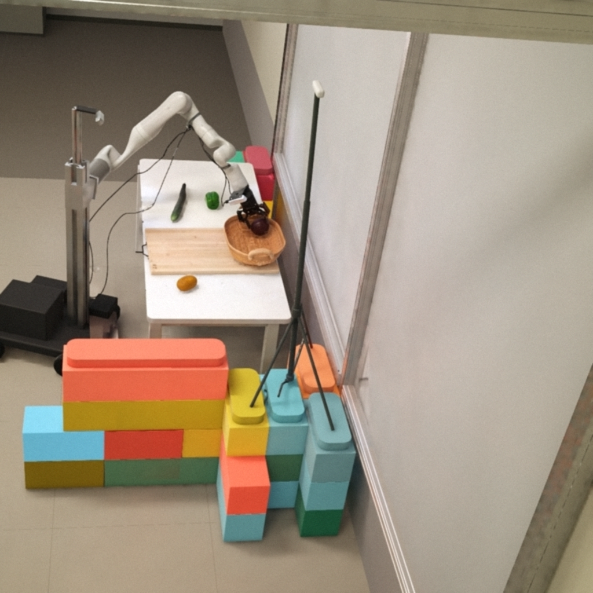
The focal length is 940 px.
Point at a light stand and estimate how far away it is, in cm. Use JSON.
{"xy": [296, 312], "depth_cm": 346.0}
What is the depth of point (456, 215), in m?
2.654
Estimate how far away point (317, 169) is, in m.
4.417
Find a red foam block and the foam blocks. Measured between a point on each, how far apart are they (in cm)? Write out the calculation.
Red foam block: pixel (124, 368), depth ≈ 346.1 cm
Foam blocks: pixel (211, 447), depth ≈ 375.1 cm
Offset across the image ≈ 44.8 cm
Depth offset = 375.1 - 346.1 = 29.0 cm
Total distance = √(offset across the image² + depth offset²) = √(44.8² + 29.0²) = 53.4 cm
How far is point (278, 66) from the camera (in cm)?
553.0
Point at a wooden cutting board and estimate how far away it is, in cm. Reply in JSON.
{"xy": [165, 248], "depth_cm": 423.4}
